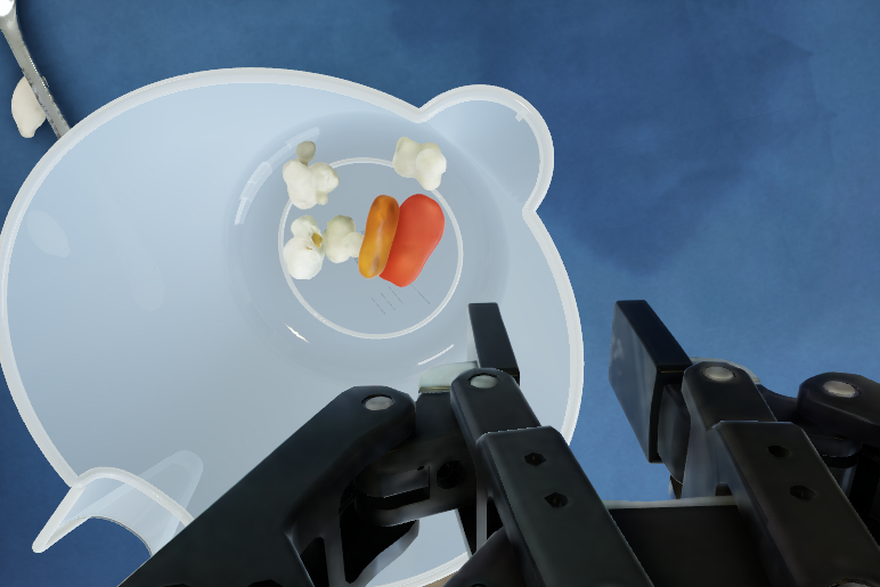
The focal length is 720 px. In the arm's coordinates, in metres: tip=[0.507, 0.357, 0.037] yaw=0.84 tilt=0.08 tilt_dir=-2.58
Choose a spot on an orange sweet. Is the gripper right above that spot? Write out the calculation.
Orange sweet: at (385, 210)
Where the gripper would land: (544, 299)
Gap right in the image: about -0.050 m
Gap up in the image: about 0.010 m
Image right, in the arm's axes = (cos(yaw), sin(yaw)) = (cos(0.84), sin(0.84)) = (0.667, 0.745)
Image up, in the arm's axes = (-sin(yaw), cos(yaw)) = (-0.745, 0.667)
Move = gap right * image right + gap up * image up = -0.050 * (0.667, 0.745) + 0.010 * (-0.745, 0.667) = (-0.041, -0.031) m
Target = tip + move = (0.507, 0.357) + (-0.041, -0.031) = (0.466, 0.326) m
Length of the move = sqrt((-0.041)^2 + (-0.031)^2) = 0.051 m
Lined up (within 0.02 m)? 0.051 >= 0.02, so no
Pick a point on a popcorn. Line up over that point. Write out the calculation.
Popcorn: at (307, 239)
Where the gripper would land: (544, 299)
Gap right in the image: about -0.082 m
Gap up in the image: about -0.003 m
Image right, in the arm's axes = (cos(yaw), sin(yaw)) = (cos(0.84), sin(0.84)) = (0.667, 0.745)
Image up, in the arm's axes = (-sin(yaw), cos(yaw)) = (-0.745, 0.667)
Move = gap right * image right + gap up * image up = -0.082 * (0.667, 0.745) + (-0.003) * (-0.745, 0.667) = (-0.052, -0.063) m
Target = tip + move = (0.507, 0.357) + (-0.052, -0.063) = (0.455, 0.294) m
Length of the move = sqrt((-0.052)^2 + (-0.063)^2) = 0.082 m
Already lined up (within 0.02 m)? 0.082 >= 0.02, so no
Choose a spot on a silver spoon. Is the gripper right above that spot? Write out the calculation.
Silver spoon: at (39, 84)
Where the gripper would land: (544, 299)
Gap right in the image: about -0.173 m
Gap up in the image: about 0.052 m
Image right, in the arm's axes = (cos(yaw), sin(yaw)) = (cos(0.84), sin(0.84)) = (0.667, 0.745)
Image up, in the arm's axes = (-sin(yaw), cos(yaw)) = (-0.745, 0.667)
Move = gap right * image right + gap up * image up = -0.173 * (0.667, 0.745) + 0.052 * (-0.745, 0.667) = (-0.154, -0.094) m
Target = tip + move = (0.507, 0.357) + (-0.154, -0.094) = (0.353, 0.263) m
Length of the move = sqrt((-0.154)^2 + (-0.094)^2) = 0.180 m
Lined up (within 0.02 m)? 0.180 >= 0.02, so no
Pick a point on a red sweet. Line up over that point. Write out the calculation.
Red sweet: at (409, 255)
Where the gripper would land: (544, 299)
Gap right in the image: about -0.043 m
Gap up in the image: about -0.009 m (as if seen from straight overhead; perspective puts the point's pixel above the landing spot)
Image right, in the arm's axes = (cos(yaw), sin(yaw)) = (cos(0.84), sin(0.84)) = (0.667, 0.745)
Image up, in the arm's axes = (-sin(yaw), cos(yaw)) = (-0.745, 0.667)
Move = gap right * image right + gap up * image up = -0.043 * (0.667, 0.745) + (-0.009) * (-0.745, 0.667) = (-0.022, -0.038) m
Target = tip + move = (0.507, 0.357) + (-0.022, -0.038) = (0.485, 0.319) m
Length of the move = sqrt((-0.022)^2 + (-0.038)^2) = 0.044 m
Already lined up (within 0.02 m)? 0.044 >= 0.02, so no
